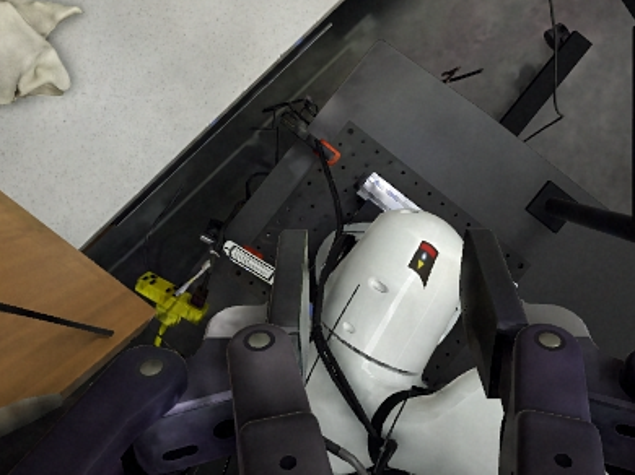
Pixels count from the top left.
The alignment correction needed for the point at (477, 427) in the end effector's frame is 87 mm to the right and 272 mm down.
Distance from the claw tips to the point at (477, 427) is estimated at 338 mm.
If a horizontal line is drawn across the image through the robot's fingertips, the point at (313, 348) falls below it.
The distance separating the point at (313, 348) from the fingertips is 412 mm.
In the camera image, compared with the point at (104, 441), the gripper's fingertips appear higher.
